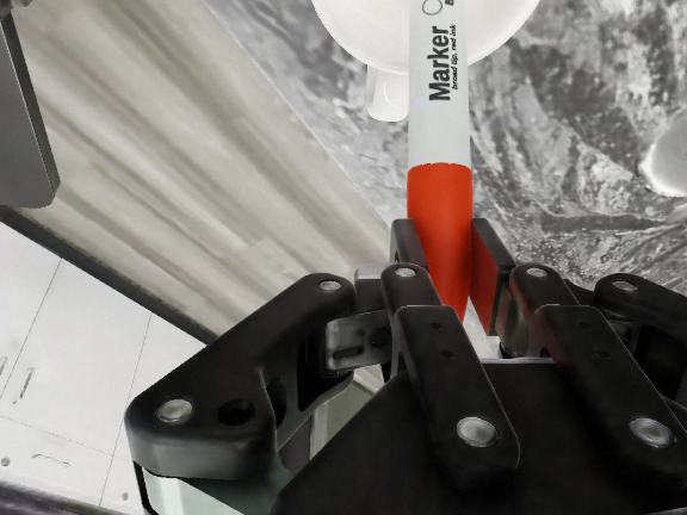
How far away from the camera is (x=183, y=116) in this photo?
59.52 inches

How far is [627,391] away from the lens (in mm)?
82

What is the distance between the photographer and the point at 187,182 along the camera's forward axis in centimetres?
170.7

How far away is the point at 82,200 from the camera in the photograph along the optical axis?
69.61 inches

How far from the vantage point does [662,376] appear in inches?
4.85

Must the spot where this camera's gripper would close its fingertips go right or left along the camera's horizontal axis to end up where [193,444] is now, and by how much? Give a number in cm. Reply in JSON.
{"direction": "left", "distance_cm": 5.3}

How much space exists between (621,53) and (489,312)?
0.263 meters

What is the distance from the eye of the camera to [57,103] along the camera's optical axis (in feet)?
4.855

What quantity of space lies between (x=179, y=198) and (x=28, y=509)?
1.002 m

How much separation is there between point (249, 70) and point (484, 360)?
1424 millimetres

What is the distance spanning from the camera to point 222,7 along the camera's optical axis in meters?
0.303

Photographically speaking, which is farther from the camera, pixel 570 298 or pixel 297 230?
pixel 297 230

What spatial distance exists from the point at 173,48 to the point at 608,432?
1.471 m

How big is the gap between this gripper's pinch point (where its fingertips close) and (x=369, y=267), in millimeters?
40

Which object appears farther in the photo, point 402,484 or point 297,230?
point 297,230

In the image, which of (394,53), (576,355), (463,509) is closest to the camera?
(463,509)

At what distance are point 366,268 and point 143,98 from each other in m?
1.502

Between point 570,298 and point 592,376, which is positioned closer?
point 592,376

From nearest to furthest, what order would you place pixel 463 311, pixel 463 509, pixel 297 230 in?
pixel 463 509
pixel 463 311
pixel 297 230

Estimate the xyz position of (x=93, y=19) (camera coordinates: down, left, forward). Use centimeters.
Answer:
(-57.6, 60.5, 129.9)

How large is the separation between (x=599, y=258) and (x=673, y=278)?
0.087 m

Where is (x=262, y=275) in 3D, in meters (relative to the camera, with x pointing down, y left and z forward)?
(0.072, 0.314, 2.081)

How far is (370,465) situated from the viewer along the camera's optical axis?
77 mm

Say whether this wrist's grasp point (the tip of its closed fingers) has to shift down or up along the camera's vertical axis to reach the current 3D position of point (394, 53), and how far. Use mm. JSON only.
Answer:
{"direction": "up", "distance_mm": 81}

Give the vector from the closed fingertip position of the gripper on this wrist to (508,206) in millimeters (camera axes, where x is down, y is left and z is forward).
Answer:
(-37, -102, 252)

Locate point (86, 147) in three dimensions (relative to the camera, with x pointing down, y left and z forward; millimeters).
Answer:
(-328, 765, 1597)

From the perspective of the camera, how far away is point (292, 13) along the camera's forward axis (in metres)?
0.305
